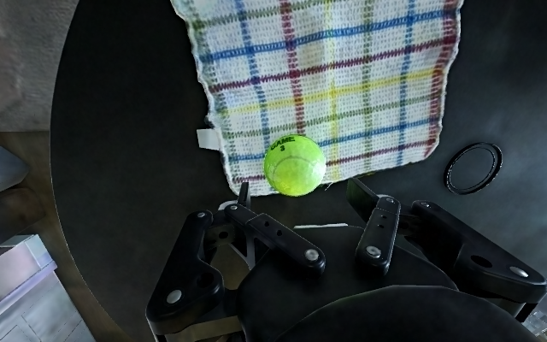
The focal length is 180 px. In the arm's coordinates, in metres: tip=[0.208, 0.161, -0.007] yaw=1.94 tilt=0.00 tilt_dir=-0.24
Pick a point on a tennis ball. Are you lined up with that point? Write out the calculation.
Tennis ball: at (291, 157)
Where the gripper would land: (294, 182)
Error right in the picture ~ -0.003 m
Error up in the picture ~ 0.024 m
Picture right, in the arm's axes = (cos(yaw), sin(yaw)) = (cos(1.94), sin(1.94)) = (-0.361, 0.933)
Picture up, in the arm's axes = (-sin(yaw), cos(yaw)) = (-0.933, -0.361)
Move = error right * picture right + error up * picture up = -0.003 * (-0.361, 0.933) + 0.024 * (-0.933, -0.361) = (-0.021, -0.011) m
Target = tip + move = (0.208, 0.161) + (-0.021, -0.011) = (0.187, 0.150) m
Length of the move = sqrt((-0.021)**2 + (-0.011)**2) = 0.024 m
Lined up (within 0.02 m)? 0.024 >= 0.02, so no
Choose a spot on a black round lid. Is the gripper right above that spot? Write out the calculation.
Black round lid: at (479, 168)
Where the gripper would land: (294, 182)
Error right in the picture ~ 0.285 m
Error up in the picture ~ -0.021 m, ignoring height (the point only appears above the landing spot because of the viewpoint)
Picture right, in the arm's axes = (cos(yaw), sin(yaw)) = (cos(1.94), sin(1.94)) = (-0.361, 0.933)
Picture up, in the arm's axes = (-sin(yaw), cos(yaw)) = (-0.933, -0.361)
Move = error right * picture right + error up * picture up = 0.285 * (-0.361, 0.933) + (-0.021) * (-0.933, -0.361) = (-0.083, 0.273) m
Target = tip + move = (0.208, 0.161) + (-0.083, 0.273) = (0.125, 0.434) m
Length of the move = sqrt((-0.083)**2 + 0.273**2) = 0.285 m
Lined up (within 0.02 m)? 0.285 >= 0.02, so no
